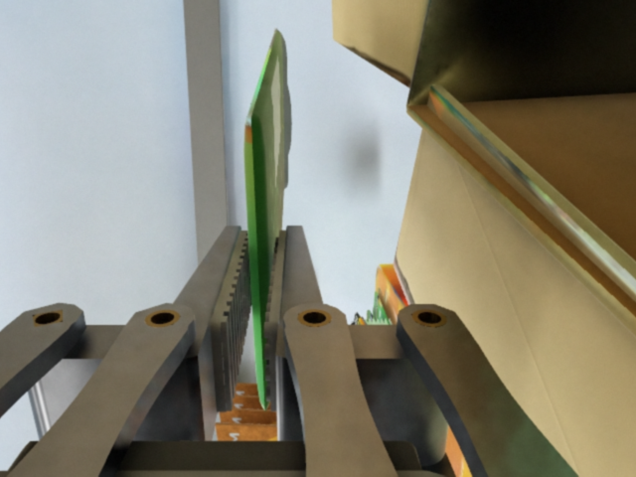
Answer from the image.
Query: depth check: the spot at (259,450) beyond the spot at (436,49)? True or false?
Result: false
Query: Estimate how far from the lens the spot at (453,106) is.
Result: 22.8 centimetres
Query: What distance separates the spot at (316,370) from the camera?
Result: 7.4 centimetres
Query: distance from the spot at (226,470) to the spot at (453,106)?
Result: 20.1 centimetres
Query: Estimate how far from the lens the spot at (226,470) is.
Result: 6.2 centimetres
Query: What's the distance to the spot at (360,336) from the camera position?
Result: 9.1 centimetres
